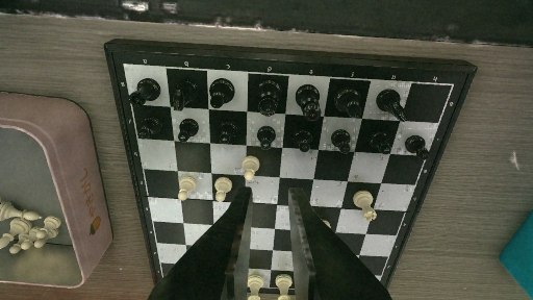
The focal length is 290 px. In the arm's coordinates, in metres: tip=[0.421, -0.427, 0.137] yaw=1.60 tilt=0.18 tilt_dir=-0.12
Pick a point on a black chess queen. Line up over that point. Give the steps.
Black chess queen: pixel (270, 85)
Going straight down, the gripper lands at: (272, 135)
Gap right in the picture ≈ -0.002 m
Gap up in the picture ≈ 0.043 m
Picture right, in the arm's axes = (cos(yaw), sin(yaw)) = (cos(1.60), sin(1.60)) = (-0.029, 1.000)
Picture up, in the arm's axes = (-sin(yaw), cos(yaw)) = (-1.000, -0.029)
Move = gap right * picture right + gap up * picture up = -0.002 * (-0.029, 1.000) + 0.043 * (-1.000, -0.029) = (-0.043, -0.003) m
Target = tip + move = (0.421, -0.427) + (-0.043, -0.003) = (0.378, -0.430) m
Length of the move = sqrt((-0.043)^2 + (-0.003)^2) = 0.043 m
Already lined up (within 0.02 m)? 0.043 >= 0.02, so no
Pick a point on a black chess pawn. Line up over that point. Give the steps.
Black chess pawn: pixel (304, 138)
Going straight down, the gripper lands at: (272, 135)
Gap right in the picture ≈ 0.026 m
Gap up in the picture ≈ -0.001 m
Picture right, in the arm's axes = (cos(yaw), sin(yaw)) = (cos(1.60), sin(1.60)) = (-0.029, 1.000)
Picture up, in the arm's axes = (-sin(yaw), cos(yaw)) = (-1.000, -0.029)
Move = gap right * picture right + gap up * picture up = 0.026 * (-0.029, 1.000) + (-0.001) * (-1.000, -0.029) = (0.000, 0.026) m
Target = tip + move = (0.421, -0.427) + (0.000, 0.026) = (0.421, -0.401) m
Length of the move = sqrt(0.000^2 + 0.026^2) = 0.026 m
Already lined up (within 0.02 m)? 0.026 >= 0.02, so no
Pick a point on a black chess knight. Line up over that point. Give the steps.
Black chess knight: pixel (191, 92)
Going straight down, the gripper lands at: (272, 135)
Gap right in the picture ≈ -0.063 m
Gap up in the picture ≈ 0.038 m
Picture right, in the arm's axes = (cos(yaw), sin(yaw)) = (cos(1.60), sin(1.60)) = (-0.029, 1.000)
Picture up, in the arm's axes = (-sin(yaw), cos(yaw)) = (-1.000, -0.029)
Move = gap right * picture right + gap up * picture up = -0.063 * (-0.029, 1.000) + 0.038 * (-1.000, -0.029) = (-0.036, -0.064) m
Target = tip + move = (0.421, -0.427) + (-0.036, -0.064) = (0.385, -0.491) m
Length of the move = sqrt((-0.036)^2 + (-0.064)^2) = 0.073 m
Already lined up (within 0.02 m)? 0.073 >= 0.02, so no
